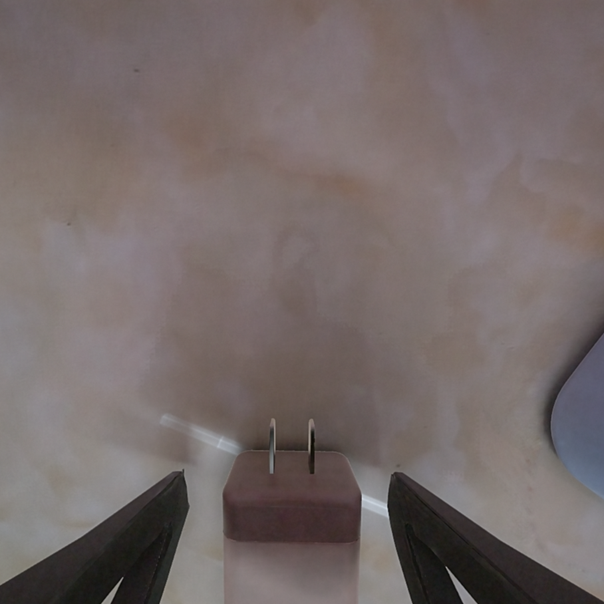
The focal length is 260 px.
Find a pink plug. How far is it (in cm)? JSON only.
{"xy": [268, 587], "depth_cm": 7.4}
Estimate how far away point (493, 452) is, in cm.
9.8
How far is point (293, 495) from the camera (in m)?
0.073
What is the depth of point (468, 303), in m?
0.093
